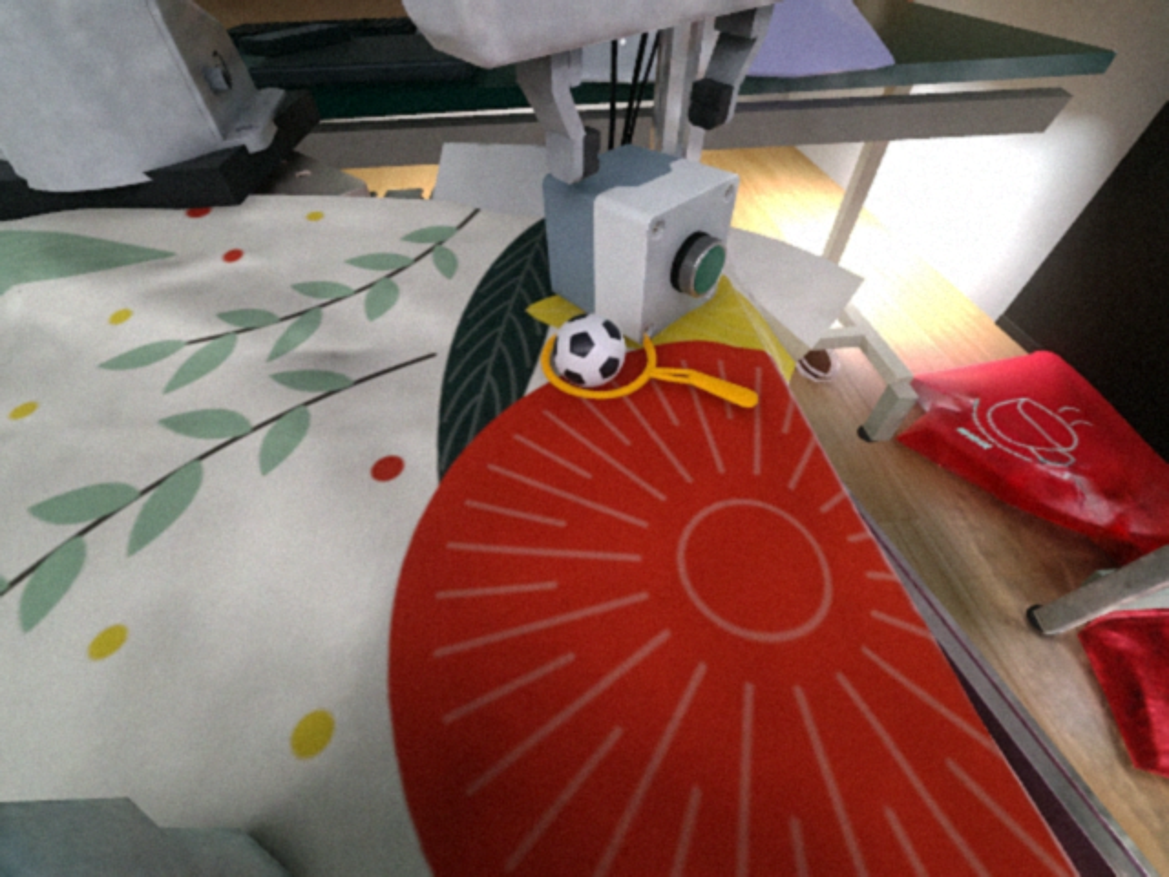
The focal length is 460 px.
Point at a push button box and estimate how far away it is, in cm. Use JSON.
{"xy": [656, 249], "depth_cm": 20.7}
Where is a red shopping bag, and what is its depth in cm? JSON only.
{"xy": [1076, 461], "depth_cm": 97.9}
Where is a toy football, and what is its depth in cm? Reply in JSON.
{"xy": [600, 359], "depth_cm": 20.5}
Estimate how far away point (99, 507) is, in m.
0.188
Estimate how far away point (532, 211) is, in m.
0.349
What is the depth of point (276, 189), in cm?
36.8
